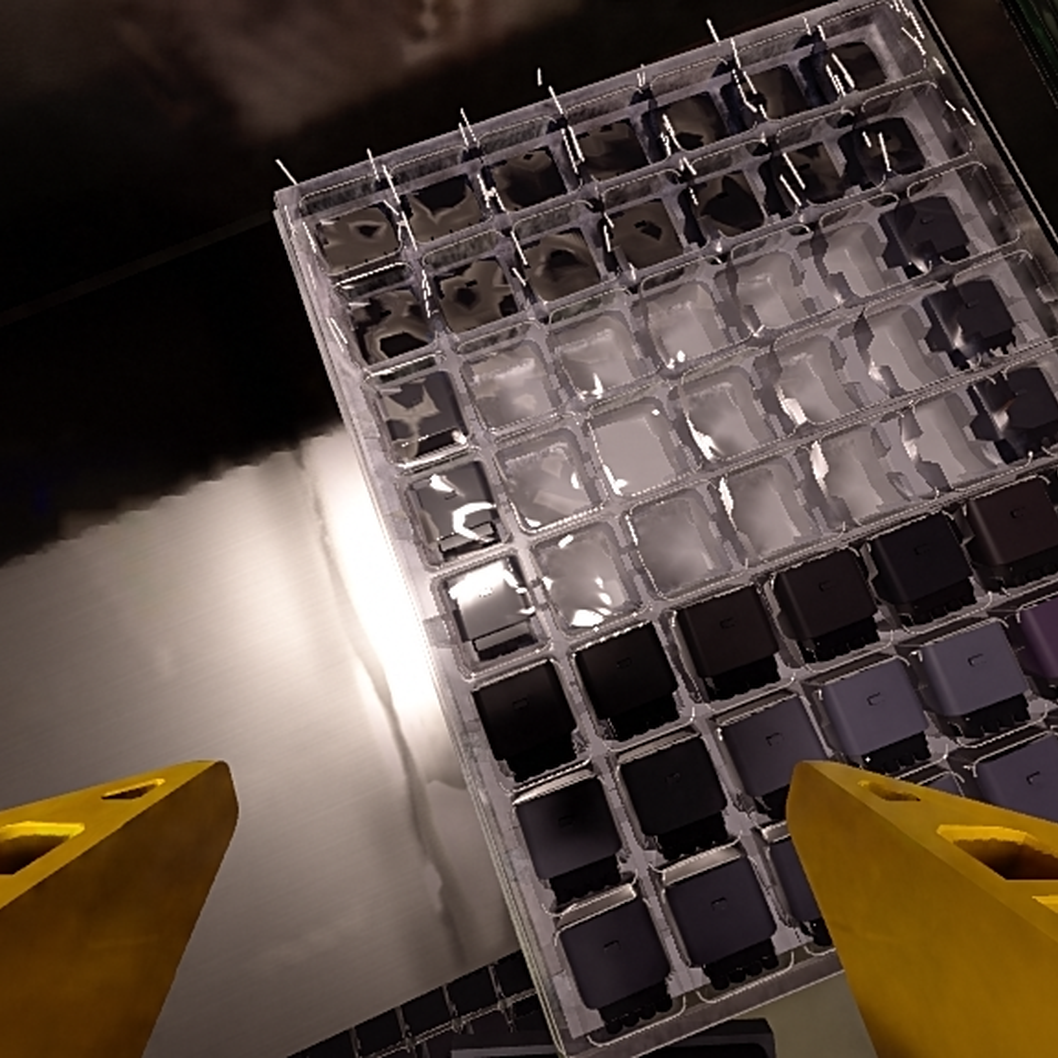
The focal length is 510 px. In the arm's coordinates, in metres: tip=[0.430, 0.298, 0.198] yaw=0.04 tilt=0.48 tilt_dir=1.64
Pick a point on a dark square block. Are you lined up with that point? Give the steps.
Dark square block: at (636, 682)
Where the gripper would land: (519, 649)
Gap right in the image ~ 0.064 m
Gap up in the image ~ -0.016 m
Image right, in the arm's axes = (cos(yaw), sin(yaw)) = (cos(0.04), sin(0.04)) = (0.999, 0.040)
Image up, in the arm's axes = (-sin(yaw), cos(yaw)) = (-0.040, 0.999)
Move = gap right * image right + gap up * image up = 0.064 * (0.999, 0.040) + (-0.016) * (-0.040, 0.999) = (0.065, -0.013) m
Goal = tip + move = (0.430, 0.298) + (0.065, -0.013) = (0.495, 0.285) m
Length of the move = sqrt(0.065**2 + (-0.013)**2) = 0.066 m
Lined up (within 0.02 m)? 0.066 >= 0.02, so no
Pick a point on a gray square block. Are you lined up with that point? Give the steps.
Gray square block: at (979, 698)
Where the gripper would land: (519, 649)
Gap right in the image ~ 0.249 m
Gap up in the image ~ -0.023 m
Image right, in the arm's axes = (cos(yaw), sin(yaw)) = (cos(0.04), sin(0.04)) = (0.999, 0.040)
Image up, in the arm's axes = (-sin(yaw), cos(yaw)) = (-0.040, 0.999)
Move = gap right * image right + gap up * image up = 0.249 * (0.999, 0.040) + (-0.023) * (-0.040, 0.999) = (0.250, -0.013) m
Goal = tip + move = (0.430, 0.298) + (0.250, -0.013) = (0.680, 0.285) m
Length of the move = sqrt(0.250**2 + (-0.013)**2) = 0.250 m
Lined up (within 0.02 m)? 0.250 >= 0.02, so no
